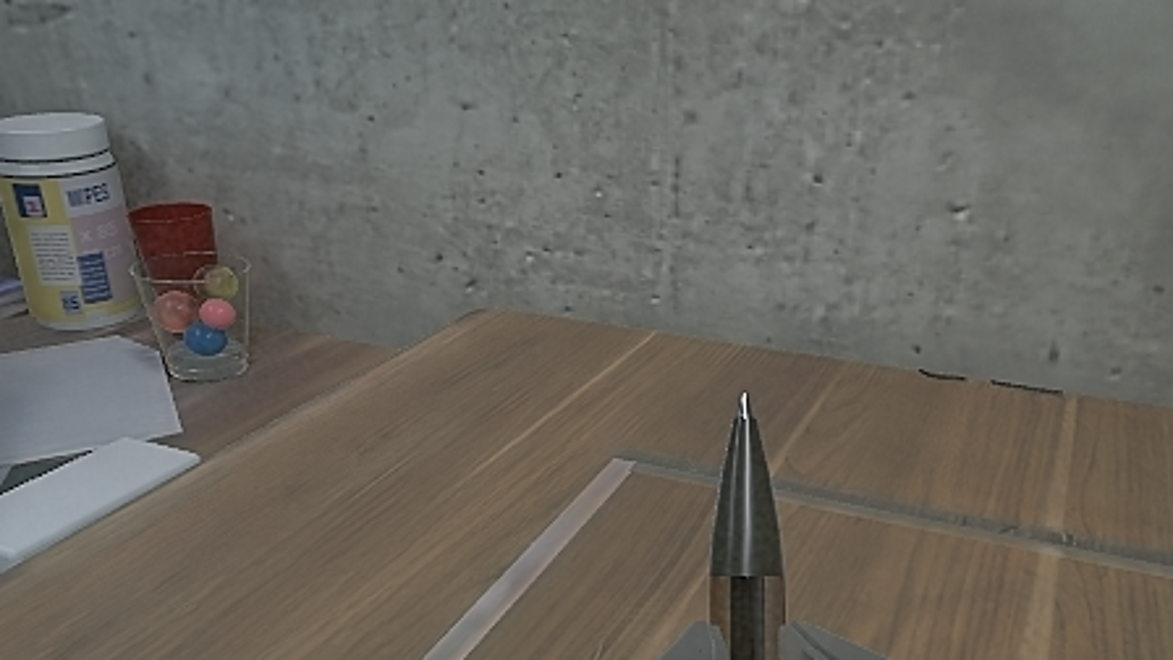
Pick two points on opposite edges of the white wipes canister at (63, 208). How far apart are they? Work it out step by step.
True size ≈ 21.7 cm
Edges: (43, 115), (89, 329)
Apparent size = sqrt((89 - 43)^2 + (329 - 115)^2) = 219 px
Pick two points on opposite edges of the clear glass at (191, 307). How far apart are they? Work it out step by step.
True size ≈ 12.7 cm
Edges: (191, 251), (191, 379)
Apparent size = 379 - 251 = 128 px
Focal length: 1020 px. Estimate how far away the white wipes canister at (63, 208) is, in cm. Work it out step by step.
Distance = focal length * true size / apparent size = 1020 * 21.7 / 219 = 101.1 cm
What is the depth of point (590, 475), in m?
0.650
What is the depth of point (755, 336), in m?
0.866
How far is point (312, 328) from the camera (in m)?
1.062
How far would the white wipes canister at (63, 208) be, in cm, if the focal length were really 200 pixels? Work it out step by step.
Distance = focal length * true size / apparent size = 200 * 21.7 / 219 = 19.8 cm
